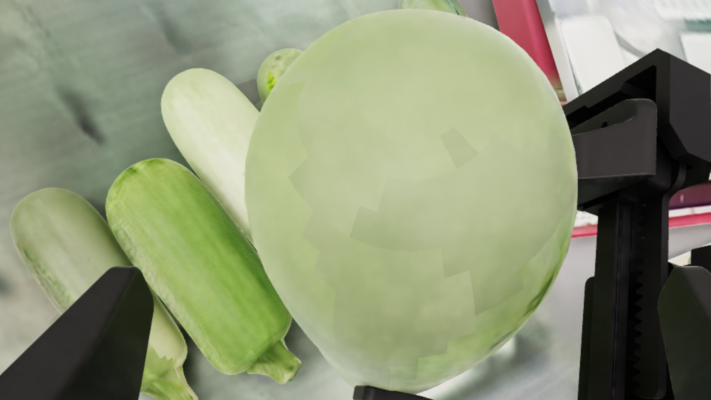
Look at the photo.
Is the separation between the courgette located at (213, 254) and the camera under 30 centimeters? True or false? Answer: false
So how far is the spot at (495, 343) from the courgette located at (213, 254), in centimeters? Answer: About 34.8 centimeters, straight-line.
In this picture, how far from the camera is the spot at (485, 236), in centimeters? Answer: The spot at (485, 236) sits about 8.4 centimeters away.
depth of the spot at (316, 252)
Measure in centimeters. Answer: The spot at (316, 252) sits about 8.9 centimeters away.
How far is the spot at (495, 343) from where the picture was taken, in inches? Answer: 4.4 inches.
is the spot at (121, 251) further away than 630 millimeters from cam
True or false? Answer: false
